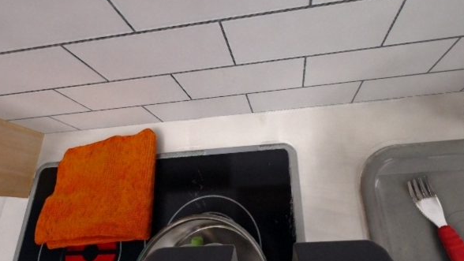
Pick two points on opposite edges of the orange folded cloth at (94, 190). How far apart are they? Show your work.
Actual size ≈ 10.1 cm
Edge pixels: (90, 143), (100, 243)
Apparent size = √((100 - 90)² + (243 - 143)²) = 100 px
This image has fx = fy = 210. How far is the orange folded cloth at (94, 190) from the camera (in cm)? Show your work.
Distance from the camera = focal length · actual size / apparent size = 210 · 10.1 / 100 = 21.2 cm
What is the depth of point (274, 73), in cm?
16.5
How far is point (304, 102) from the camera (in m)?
0.209
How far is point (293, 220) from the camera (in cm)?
18.4
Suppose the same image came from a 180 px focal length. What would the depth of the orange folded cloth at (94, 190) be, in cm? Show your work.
Distance from the camera = focal length · actual size / apparent size = 180 · 10.1 / 100 = 18.2 cm
